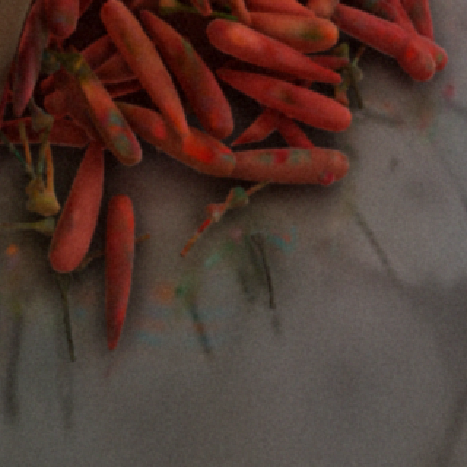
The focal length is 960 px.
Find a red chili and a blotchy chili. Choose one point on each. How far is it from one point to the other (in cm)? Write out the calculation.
Red chili: pixel (79, 203), depth: about 34.2 cm
Blotchy chili: pixel (285, 170), depth: about 35.8 cm
Offset in the image plane: about 7.6 cm
Depth offset = 35.8 - 34.2 = 1.6 cm
Total distance = sqrt(offset in the image plane^2 + depth offset^2) = sqrt(7.6^2 + 1.6^2) = 7.8 cm
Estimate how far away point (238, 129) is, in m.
0.375
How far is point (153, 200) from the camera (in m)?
0.359
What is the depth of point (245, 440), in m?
0.329
